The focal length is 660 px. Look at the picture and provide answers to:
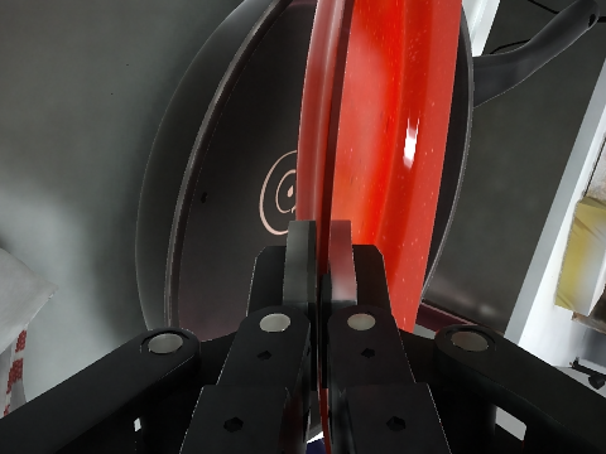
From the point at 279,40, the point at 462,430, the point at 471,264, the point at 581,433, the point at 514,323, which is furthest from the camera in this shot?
the point at 471,264

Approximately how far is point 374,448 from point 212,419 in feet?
0.073

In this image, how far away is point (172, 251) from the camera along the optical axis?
0.271m

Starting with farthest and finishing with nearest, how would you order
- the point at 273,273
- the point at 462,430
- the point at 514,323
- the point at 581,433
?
the point at 514,323
the point at 273,273
the point at 462,430
the point at 581,433

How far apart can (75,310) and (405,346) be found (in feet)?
0.773

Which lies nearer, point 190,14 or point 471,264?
point 190,14

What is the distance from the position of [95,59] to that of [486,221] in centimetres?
184.7

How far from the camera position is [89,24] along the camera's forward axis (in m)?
0.275

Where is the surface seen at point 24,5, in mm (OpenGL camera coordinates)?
(-105, 84, -251)

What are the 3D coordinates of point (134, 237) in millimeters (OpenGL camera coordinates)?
(-84, -5, -332)

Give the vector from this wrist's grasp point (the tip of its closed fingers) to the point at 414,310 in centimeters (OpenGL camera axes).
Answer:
(5.4, -3.7, -17.9)

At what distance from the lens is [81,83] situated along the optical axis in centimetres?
28.1

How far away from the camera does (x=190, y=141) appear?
0.275 meters

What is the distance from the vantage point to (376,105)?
26.4 cm

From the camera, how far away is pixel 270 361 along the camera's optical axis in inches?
4.20

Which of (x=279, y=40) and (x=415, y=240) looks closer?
(x=415, y=240)

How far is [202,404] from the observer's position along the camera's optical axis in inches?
3.61

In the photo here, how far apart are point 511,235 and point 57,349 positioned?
1811mm

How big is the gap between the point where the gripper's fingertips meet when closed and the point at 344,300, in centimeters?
3.7

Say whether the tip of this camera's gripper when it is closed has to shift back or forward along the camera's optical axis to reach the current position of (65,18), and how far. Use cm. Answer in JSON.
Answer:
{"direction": "forward", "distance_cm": 10.6}

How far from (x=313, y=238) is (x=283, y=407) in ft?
0.189

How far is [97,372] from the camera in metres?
0.105

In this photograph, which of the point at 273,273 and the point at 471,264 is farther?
the point at 471,264

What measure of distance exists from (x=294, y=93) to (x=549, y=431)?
0.325 m

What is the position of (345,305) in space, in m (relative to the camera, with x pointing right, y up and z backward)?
(0.008, -0.015, -0.123)

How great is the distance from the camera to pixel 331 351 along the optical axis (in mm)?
109

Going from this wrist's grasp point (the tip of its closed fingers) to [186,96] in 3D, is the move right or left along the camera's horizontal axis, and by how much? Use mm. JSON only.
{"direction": "left", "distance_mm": 56}
